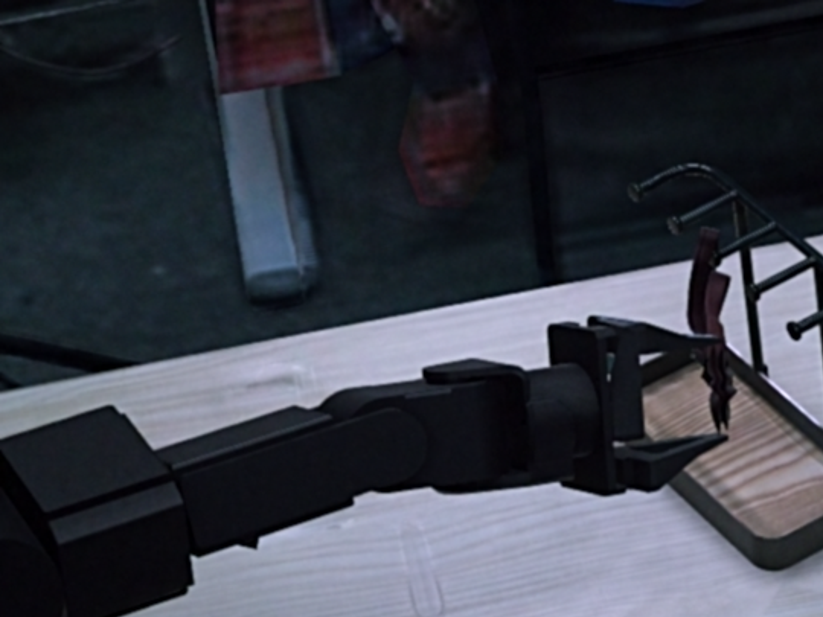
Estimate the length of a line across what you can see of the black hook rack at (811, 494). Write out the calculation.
Actual size ≈ 25.8 cm
Edges: (732, 180), (784, 569)
Size in the image = √((784 - 732)² + (569 - 180)²) = 392 px
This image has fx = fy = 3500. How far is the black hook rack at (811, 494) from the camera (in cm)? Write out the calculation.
Depth = focal length × actual size / size in the image = 3500 × 25.8 / 392 = 230.4 cm
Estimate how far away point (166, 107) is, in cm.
386.0
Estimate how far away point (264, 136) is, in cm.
375.9
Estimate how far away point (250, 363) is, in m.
2.503
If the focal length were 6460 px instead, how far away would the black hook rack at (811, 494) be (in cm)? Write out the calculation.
Depth = focal length × actual size / size in the image = 6460 × 25.8 / 392 = 425.2 cm
